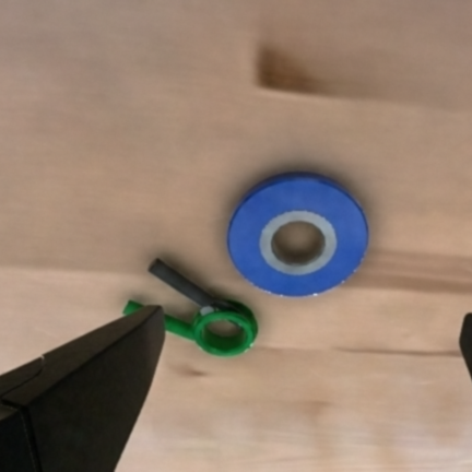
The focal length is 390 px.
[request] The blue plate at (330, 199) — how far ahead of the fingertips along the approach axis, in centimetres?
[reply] Estimated 6.8 cm.
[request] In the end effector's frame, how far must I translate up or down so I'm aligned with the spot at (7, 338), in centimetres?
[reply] The gripper should go 6.4 cm down.
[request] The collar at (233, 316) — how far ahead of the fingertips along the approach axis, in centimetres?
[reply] Estimated 7.7 cm.
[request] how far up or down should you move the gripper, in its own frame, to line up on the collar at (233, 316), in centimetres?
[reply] The gripper should go 4.2 cm down.
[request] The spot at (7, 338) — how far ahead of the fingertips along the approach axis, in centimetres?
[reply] Estimated 9.1 cm.
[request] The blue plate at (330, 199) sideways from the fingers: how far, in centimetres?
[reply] From here, 1.0 cm to the right.
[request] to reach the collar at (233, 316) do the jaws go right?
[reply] No.
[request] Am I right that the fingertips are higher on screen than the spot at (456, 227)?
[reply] No.
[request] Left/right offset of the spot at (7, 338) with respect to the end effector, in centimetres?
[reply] Probably 16.2 cm to the left.
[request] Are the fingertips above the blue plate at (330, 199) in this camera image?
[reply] No.
